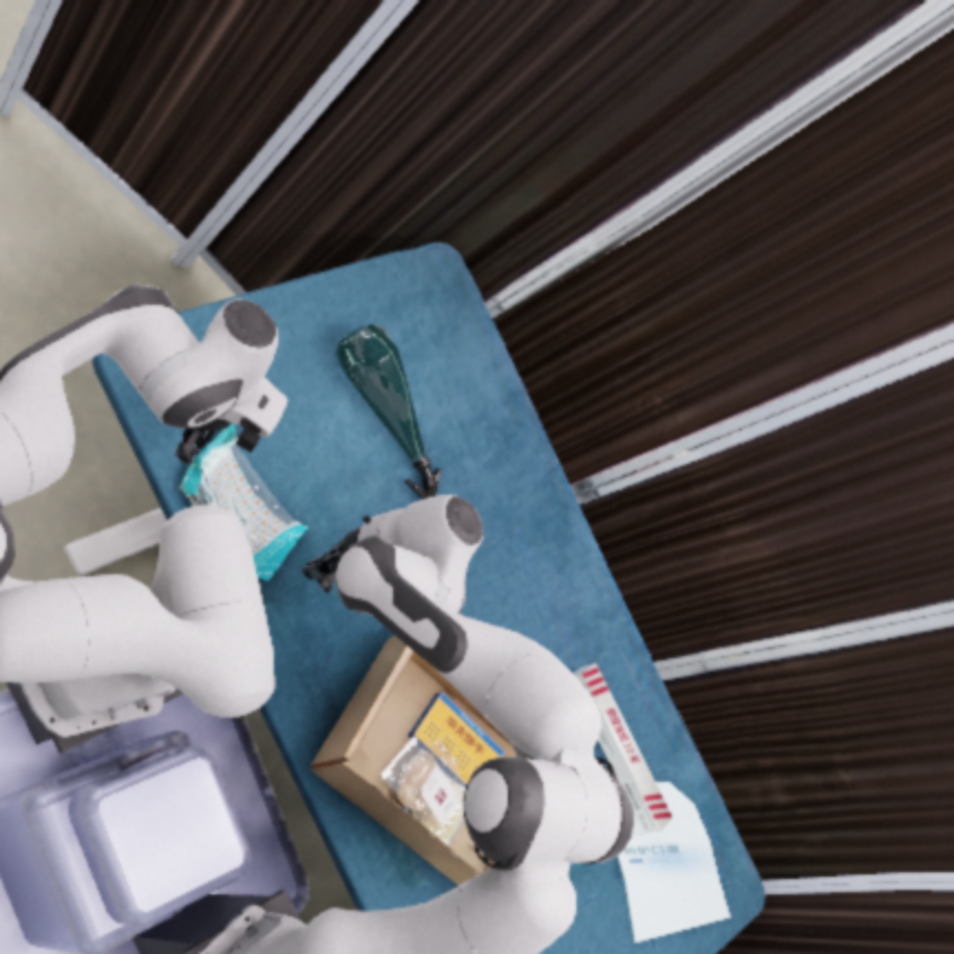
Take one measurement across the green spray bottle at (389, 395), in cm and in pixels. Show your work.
Actual span ~ 29.4 cm
Edges: (353, 331), (439, 481)
Span in the image = sqrt((439 - 353)**2 + (481 - 331)**2) = 173 px
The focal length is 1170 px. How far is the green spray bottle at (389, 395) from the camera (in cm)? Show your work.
Depth = focal length * actual span / span in the image = 1170 * 29.4 / 173 = 198.8 cm
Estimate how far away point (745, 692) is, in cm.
241.9
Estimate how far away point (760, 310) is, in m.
1.889
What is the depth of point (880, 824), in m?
2.155
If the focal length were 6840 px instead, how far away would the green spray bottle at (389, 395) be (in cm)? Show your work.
Depth = focal length * actual span / span in the image = 6840 * 29.4 / 173 = 1162.4 cm
